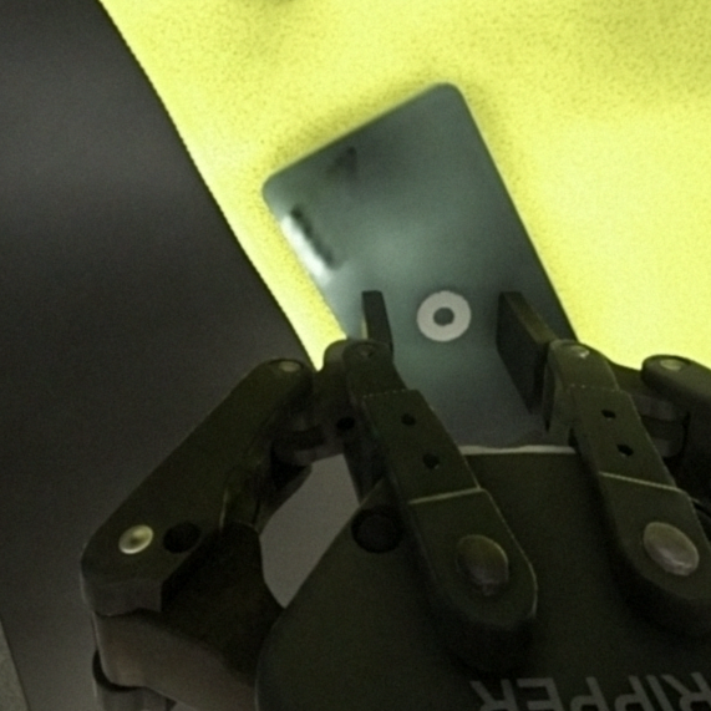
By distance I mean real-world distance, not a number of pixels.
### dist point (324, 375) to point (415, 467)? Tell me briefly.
Roughly 4.9 centimeters in a straight line.

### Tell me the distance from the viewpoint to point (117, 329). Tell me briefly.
Maybe 21.2 centimeters.

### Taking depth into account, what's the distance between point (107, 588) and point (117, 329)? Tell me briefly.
Roughly 15.7 centimeters in a straight line.

